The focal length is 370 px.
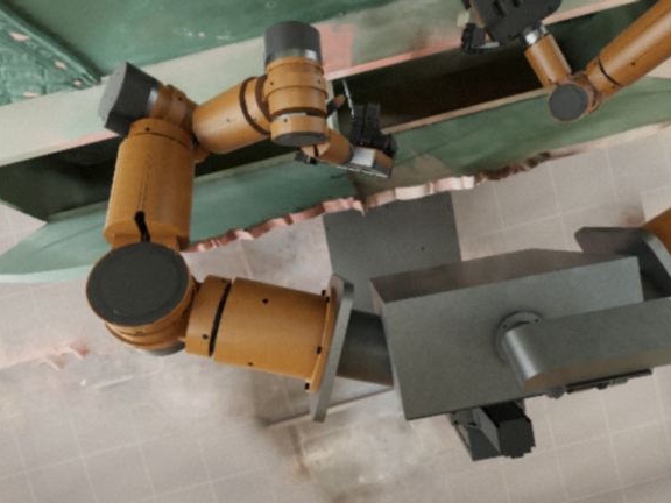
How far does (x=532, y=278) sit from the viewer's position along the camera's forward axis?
1.548 feet

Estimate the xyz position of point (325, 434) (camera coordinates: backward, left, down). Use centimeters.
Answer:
(-198.0, 4.9, 97.6)

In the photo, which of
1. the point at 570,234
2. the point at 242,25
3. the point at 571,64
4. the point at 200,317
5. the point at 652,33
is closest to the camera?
the point at 200,317

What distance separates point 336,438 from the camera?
77.94 inches

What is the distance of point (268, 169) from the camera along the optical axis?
46.03 inches

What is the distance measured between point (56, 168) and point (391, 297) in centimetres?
135.9

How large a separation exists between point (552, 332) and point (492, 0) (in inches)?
27.15

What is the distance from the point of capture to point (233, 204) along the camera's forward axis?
972mm

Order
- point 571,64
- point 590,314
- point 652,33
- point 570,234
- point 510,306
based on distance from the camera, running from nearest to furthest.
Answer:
point 590,314, point 510,306, point 652,33, point 571,64, point 570,234

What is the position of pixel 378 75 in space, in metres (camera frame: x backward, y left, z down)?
(-1.286, -0.150, -0.612)

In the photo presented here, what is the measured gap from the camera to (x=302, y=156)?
702mm

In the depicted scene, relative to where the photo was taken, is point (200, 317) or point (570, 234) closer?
point (200, 317)

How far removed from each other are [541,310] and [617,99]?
2.900ft

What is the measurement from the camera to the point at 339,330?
501 millimetres

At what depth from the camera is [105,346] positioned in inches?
77.73

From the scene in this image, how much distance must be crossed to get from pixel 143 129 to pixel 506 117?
38.25 inches

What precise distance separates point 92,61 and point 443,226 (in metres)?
1.226

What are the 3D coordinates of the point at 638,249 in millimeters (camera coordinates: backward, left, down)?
(-521, -439, -2)

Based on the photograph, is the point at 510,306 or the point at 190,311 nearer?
the point at 510,306

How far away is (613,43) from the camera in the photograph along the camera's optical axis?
2.103 feet

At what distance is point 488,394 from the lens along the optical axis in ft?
1.575

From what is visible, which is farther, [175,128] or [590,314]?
[175,128]

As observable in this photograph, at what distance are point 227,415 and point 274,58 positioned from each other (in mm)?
1933
